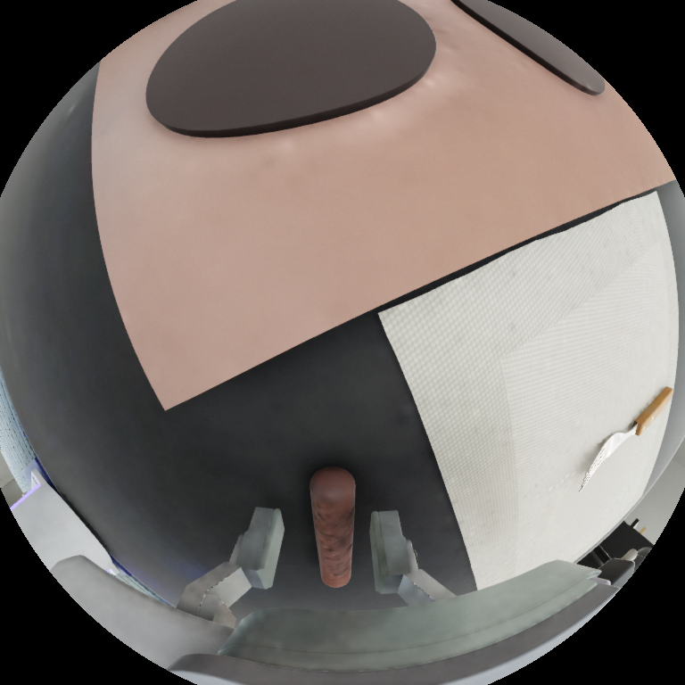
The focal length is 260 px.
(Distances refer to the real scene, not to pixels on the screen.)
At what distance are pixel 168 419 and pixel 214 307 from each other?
0.301 ft

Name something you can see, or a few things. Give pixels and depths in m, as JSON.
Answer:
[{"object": "fork", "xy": [606, 450], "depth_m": 0.110}, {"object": "brown sausage", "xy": [336, 517], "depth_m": 0.093}]

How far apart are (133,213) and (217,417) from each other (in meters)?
0.09

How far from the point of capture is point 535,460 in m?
0.11

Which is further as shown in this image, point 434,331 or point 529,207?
point 434,331

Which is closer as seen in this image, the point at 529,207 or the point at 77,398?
the point at 529,207

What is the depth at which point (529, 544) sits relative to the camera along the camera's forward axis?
0.13 meters

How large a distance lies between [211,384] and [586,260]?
0.18 meters

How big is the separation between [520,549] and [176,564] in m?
0.31

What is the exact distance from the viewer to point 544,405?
0.10 m

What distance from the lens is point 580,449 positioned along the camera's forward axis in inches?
4.36

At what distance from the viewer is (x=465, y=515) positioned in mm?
116

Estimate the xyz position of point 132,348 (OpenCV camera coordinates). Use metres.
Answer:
(-0.106, 0.003, 0.099)

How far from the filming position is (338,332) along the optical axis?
98mm

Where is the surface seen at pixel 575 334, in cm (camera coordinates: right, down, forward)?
(12.4, -0.4, 9.6)

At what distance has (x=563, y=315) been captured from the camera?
0.310ft

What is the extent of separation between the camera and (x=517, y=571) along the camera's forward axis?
0.460 ft

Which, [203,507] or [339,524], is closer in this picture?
[339,524]
